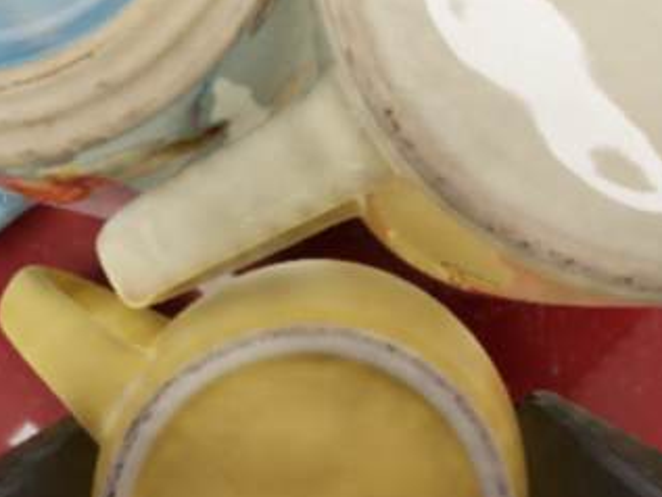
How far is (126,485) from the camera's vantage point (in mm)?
101

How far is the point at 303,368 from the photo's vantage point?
10.4 centimetres

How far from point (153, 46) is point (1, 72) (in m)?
0.018

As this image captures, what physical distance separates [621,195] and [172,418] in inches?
2.60

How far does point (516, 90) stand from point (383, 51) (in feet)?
0.060

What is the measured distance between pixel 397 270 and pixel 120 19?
12.6 centimetres

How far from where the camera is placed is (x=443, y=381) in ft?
0.333

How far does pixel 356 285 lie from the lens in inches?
4.82

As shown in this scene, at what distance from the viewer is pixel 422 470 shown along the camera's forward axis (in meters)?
0.103

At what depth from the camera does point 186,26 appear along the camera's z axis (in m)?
0.095

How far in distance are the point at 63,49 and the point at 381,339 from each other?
53 mm

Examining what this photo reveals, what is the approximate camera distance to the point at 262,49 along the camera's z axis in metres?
0.111

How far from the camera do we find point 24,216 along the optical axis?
208mm

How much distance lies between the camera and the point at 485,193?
0.316 ft

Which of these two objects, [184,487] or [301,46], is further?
[301,46]

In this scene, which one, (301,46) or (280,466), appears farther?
(301,46)

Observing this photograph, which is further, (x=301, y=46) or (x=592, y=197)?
(x=301, y=46)

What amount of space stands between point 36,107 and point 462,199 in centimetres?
5.3

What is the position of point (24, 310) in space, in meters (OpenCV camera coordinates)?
(-0.058, 0.012, 0.146)

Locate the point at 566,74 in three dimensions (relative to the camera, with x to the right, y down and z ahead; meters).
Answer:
(0.031, -0.023, 0.099)

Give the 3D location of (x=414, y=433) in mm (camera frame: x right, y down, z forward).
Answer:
(11, 25, 103)
